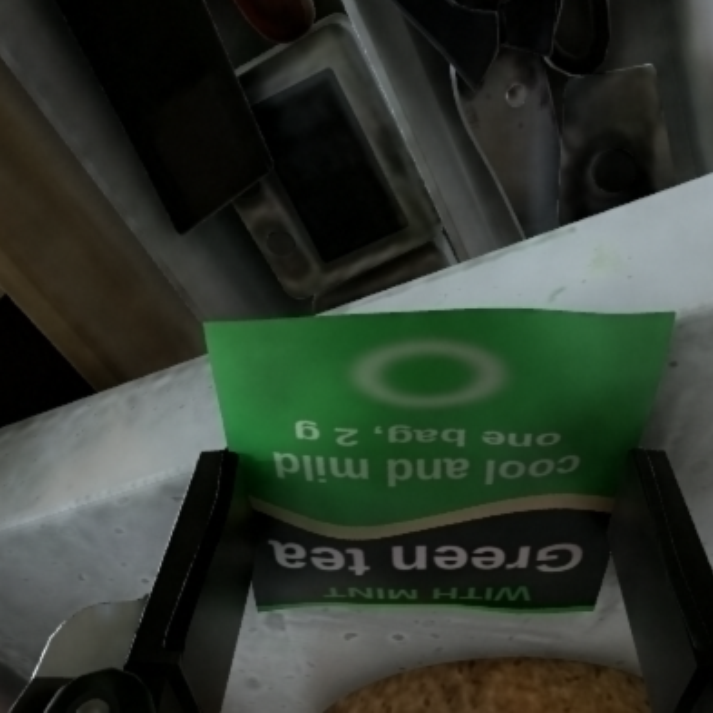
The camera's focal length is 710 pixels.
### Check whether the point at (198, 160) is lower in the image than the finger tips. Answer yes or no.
No.

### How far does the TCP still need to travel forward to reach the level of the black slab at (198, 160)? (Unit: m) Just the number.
0.13

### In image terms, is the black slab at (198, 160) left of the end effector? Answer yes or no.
Yes.

